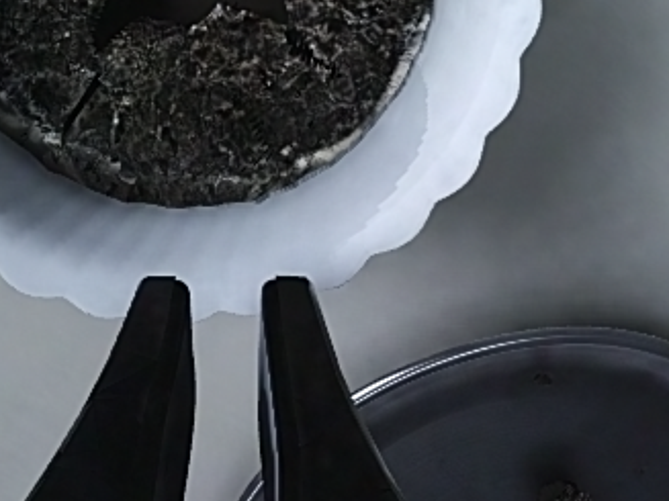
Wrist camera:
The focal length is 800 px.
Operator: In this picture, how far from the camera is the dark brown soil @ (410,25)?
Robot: 14.8 cm
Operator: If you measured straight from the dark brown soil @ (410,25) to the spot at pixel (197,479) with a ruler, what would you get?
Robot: 17.5 cm
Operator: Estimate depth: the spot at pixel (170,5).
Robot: 16.0 cm
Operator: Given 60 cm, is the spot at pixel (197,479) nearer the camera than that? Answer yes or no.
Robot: yes
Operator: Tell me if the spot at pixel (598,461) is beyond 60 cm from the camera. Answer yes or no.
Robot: no
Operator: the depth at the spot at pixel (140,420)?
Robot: 8.6 cm
